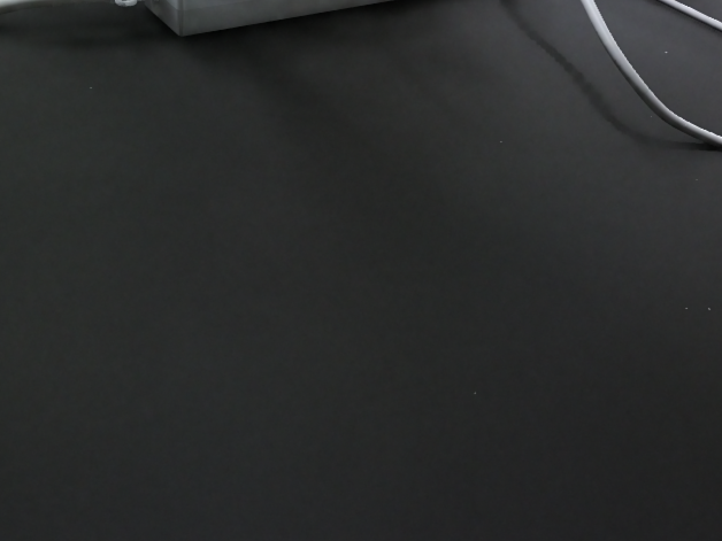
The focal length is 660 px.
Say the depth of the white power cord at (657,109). 15.4 inches
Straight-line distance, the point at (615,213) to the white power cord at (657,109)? 3.6 inches
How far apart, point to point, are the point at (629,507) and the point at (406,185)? 6.9 inches
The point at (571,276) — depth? 11.9 inches
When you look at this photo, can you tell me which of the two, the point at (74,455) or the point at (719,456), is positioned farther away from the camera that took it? the point at (719,456)
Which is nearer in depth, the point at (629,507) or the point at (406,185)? the point at (629,507)
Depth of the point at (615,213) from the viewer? 13.6 inches
